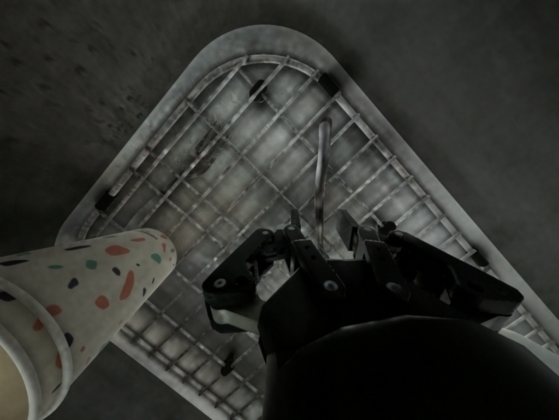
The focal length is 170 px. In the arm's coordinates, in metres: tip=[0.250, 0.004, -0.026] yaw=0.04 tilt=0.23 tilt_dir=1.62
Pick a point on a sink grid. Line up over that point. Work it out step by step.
Sink grid: pixel (327, 80)
Going straight down, the gripper lands at: (310, 211)
Error right in the picture ≈ 0.005 m
Error up in the picture ≈ 0.125 m
Picture right, in the arm's axes = (cos(yaw), sin(yaw)) = (cos(0.04), sin(0.04)) = (0.999, 0.040)
Picture up, in the arm's axes = (-sin(yaw), cos(yaw)) = (-0.040, 0.999)
Move = error right × picture right + error up × picture up = 0.005 × (0.999, 0.040) + 0.125 × (-0.040, 0.999) = (0.000, 0.125) m
Goal = tip + move = (0.250, 0.004) + (0.000, 0.125) = (0.250, 0.129) m
Distance to move = √(0.000² + 0.125²) = 0.125 m
Lined up to begin with (within 0.02 m)? 0.125 ≥ 0.02, so no
